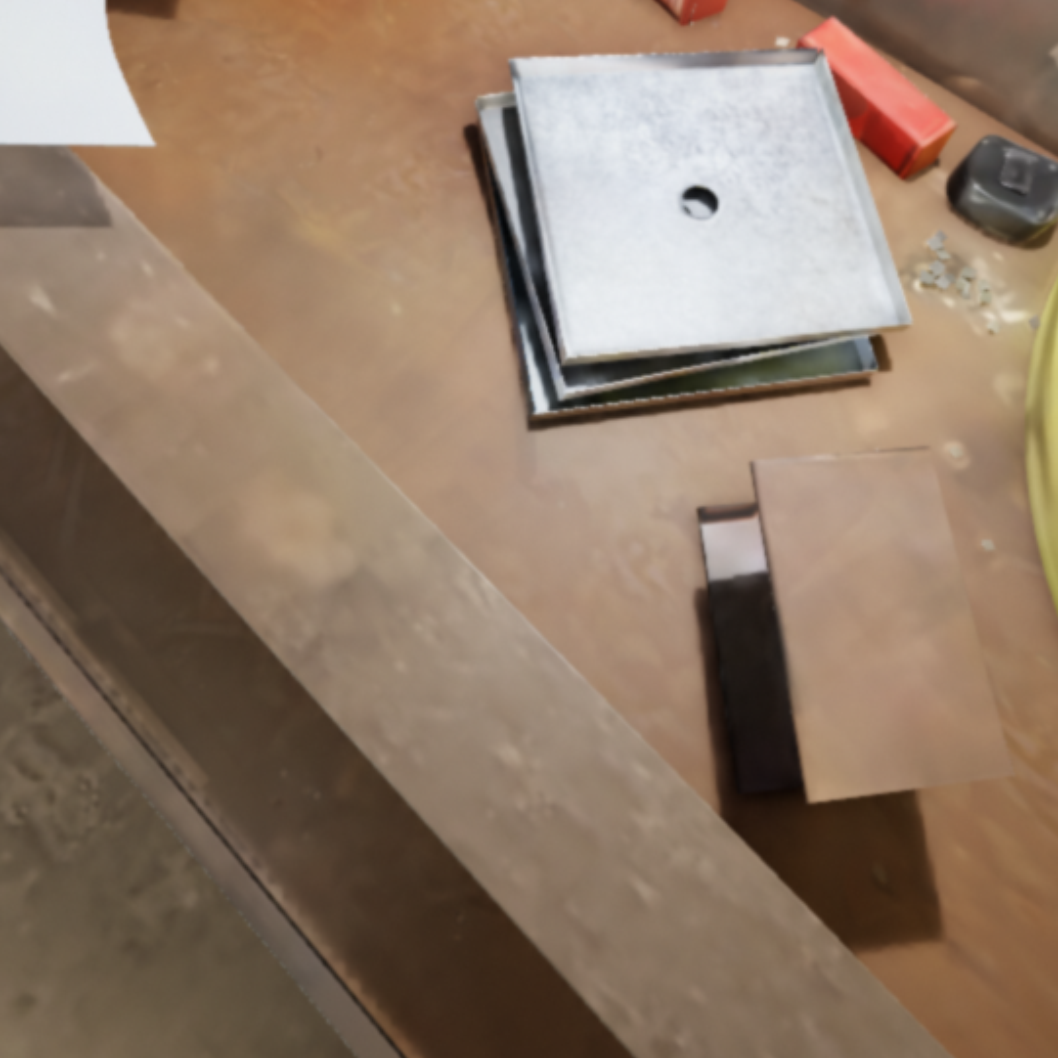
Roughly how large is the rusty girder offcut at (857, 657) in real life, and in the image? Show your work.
True span ≈ 16.4 cm
Edges: (827, 453), (877, 793)
Apparent span = √((877 − 827)² + (793 − 453)²) = 344 px
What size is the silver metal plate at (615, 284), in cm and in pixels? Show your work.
True span ≈ 23.5 cm
Edges: (536, 212), (866, 178)
Apparent span = √((866 − 536)² + (212 − 178)²) = 332 px
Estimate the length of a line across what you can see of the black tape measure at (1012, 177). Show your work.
True span ≈ 7.0 cm
Edges: (987, 232), (1026, 148)
Apparent span = √((1026 − 987)² + (232 − 148)²) = 93 px
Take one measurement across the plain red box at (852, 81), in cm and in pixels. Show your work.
True span ≈ 13.6 cm
Edges: (802, 35), (936, 158)
Apparent span = √((936 − 802)² + (158 − 35)²) = 182 px
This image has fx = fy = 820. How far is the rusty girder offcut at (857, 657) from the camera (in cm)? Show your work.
Depth = focal length × true span / apparent span = 820 × 16.4 / 344 = 39.1 cm
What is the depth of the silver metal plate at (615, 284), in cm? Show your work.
Depth = focal length × true span / apparent span = 820 × 23.5 / 332 = 58.0 cm
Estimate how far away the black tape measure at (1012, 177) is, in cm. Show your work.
Depth = focal length × true span / apparent span = 820 × 7.0 / 93 = 61.7 cm
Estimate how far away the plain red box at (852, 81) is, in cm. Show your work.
Depth = focal length × true span / apparent span = 820 × 13.6 / 182 = 61.3 cm
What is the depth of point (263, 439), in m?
0.406
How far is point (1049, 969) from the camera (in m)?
0.446
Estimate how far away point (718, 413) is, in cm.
54.1
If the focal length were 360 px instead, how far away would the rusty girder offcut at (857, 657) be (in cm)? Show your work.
Depth = focal length × true span / apparent span = 360 × 16.4 / 344 = 17.2 cm
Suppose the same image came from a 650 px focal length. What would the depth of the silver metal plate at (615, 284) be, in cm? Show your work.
Depth = focal length × true span / apparent span = 650 × 23.5 / 332 = 46.0 cm
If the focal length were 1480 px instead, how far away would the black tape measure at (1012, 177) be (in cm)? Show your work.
Depth = focal length × true span / apparent span = 1480 × 7.0 / 93 = 111.4 cm
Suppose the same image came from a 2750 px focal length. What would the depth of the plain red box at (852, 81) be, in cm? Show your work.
Depth = focal length × true span / apparent span = 2750 × 13.6 / 182 = 205.5 cm
